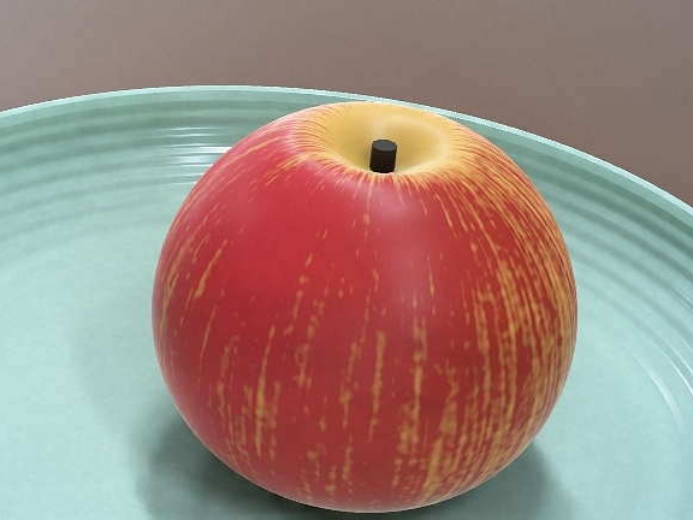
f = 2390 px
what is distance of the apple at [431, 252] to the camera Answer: 38.5 centimeters
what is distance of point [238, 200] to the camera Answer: 39.5 centimeters
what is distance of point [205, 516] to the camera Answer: 41.2 centimeters
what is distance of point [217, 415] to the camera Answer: 39.7 centimeters
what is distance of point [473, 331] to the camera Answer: 38.7 centimeters
